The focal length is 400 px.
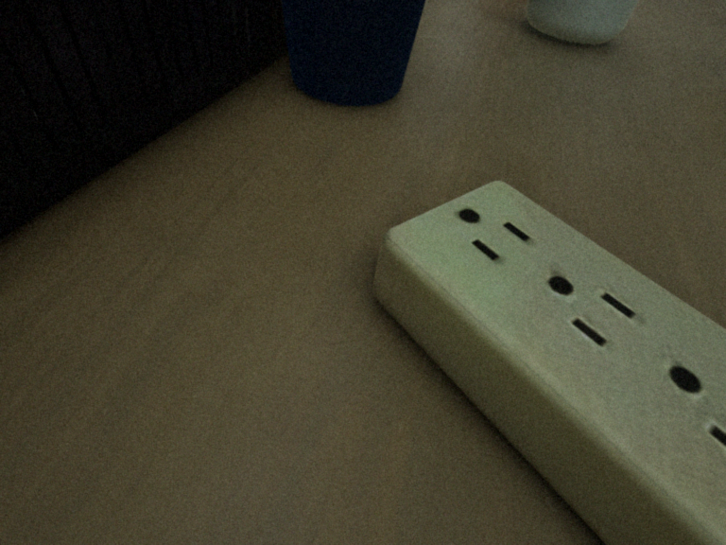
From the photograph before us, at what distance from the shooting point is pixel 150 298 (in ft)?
0.361

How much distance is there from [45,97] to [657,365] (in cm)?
17.0

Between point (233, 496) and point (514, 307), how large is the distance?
0.071m

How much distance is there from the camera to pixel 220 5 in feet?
0.545

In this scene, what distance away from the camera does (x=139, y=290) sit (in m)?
0.112

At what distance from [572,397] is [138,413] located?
9.1 cm

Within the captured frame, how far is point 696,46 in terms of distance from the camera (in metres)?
0.336

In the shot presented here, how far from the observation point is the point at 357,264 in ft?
0.416

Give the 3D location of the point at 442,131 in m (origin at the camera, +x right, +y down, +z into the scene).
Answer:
(0.039, -0.068, 0.192)

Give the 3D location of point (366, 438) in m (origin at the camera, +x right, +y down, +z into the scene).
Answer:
(0.001, 0.038, 0.091)

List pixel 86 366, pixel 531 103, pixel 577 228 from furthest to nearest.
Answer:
1. pixel 531 103
2. pixel 577 228
3. pixel 86 366

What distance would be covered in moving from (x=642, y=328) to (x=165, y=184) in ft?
0.494

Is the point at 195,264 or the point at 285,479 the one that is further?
the point at 195,264

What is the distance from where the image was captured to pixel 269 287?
11.7cm

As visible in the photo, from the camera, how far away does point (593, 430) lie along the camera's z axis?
0.071 metres

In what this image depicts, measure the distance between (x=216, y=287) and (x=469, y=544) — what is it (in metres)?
0.089

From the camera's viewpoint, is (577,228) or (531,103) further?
(531,103)

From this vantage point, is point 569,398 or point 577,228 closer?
point 569,398

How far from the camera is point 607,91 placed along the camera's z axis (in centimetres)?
24.8

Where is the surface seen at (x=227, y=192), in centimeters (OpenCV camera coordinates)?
(-4.9, -2.9, 14.4)

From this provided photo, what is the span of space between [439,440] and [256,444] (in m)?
0.042

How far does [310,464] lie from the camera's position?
86 millimetres

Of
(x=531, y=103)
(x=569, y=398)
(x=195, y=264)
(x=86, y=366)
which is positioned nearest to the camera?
(x=569, y=398)
